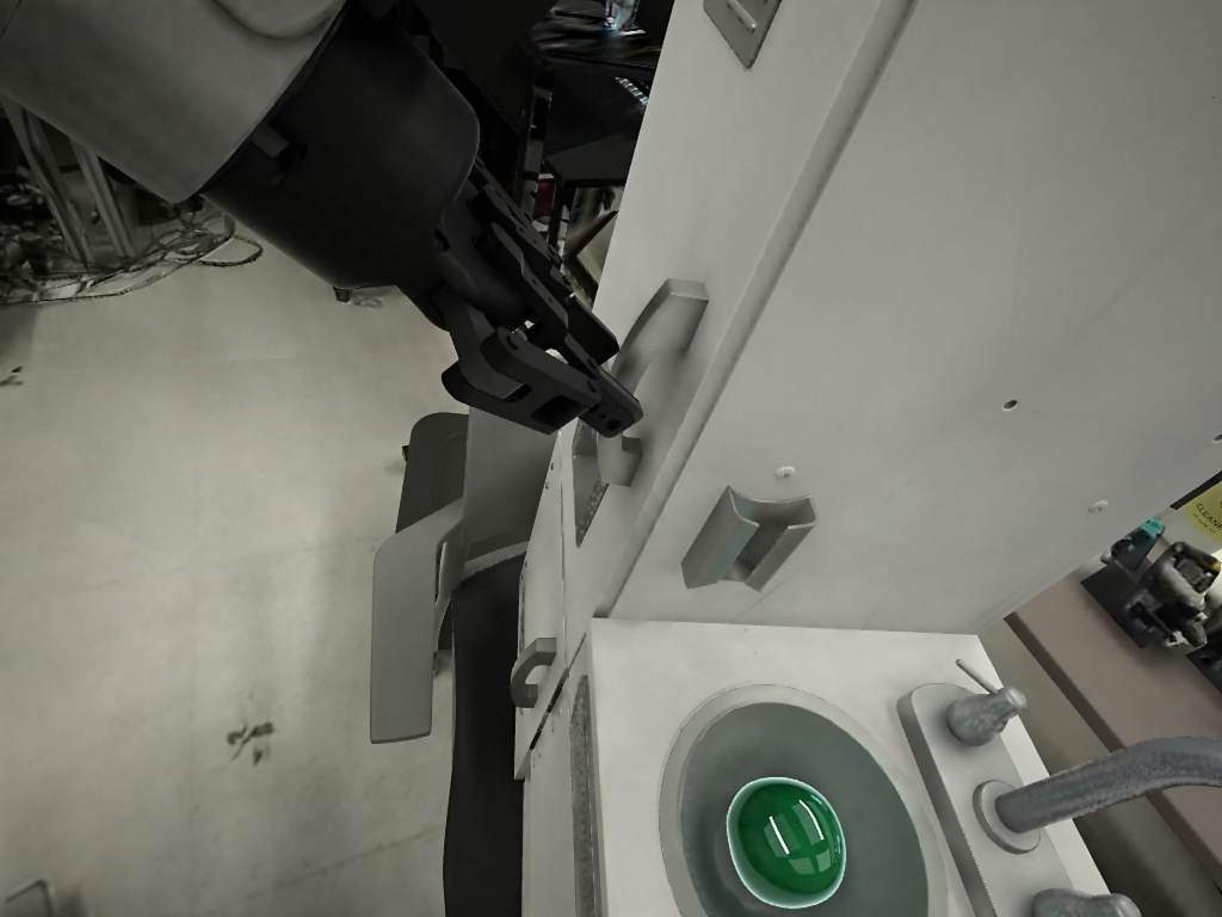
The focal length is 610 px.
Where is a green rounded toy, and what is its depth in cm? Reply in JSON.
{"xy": [776, 855], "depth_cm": 33.1}
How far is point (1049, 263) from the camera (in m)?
0.22
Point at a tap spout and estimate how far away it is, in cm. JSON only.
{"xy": [1127, 764], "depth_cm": 28.1}
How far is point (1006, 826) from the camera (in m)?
0.34
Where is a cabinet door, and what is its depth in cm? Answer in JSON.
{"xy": [548, 623], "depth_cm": 55.3}
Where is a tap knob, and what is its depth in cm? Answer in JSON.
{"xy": [981, 724], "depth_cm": 35.8}
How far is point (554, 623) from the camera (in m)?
0.52
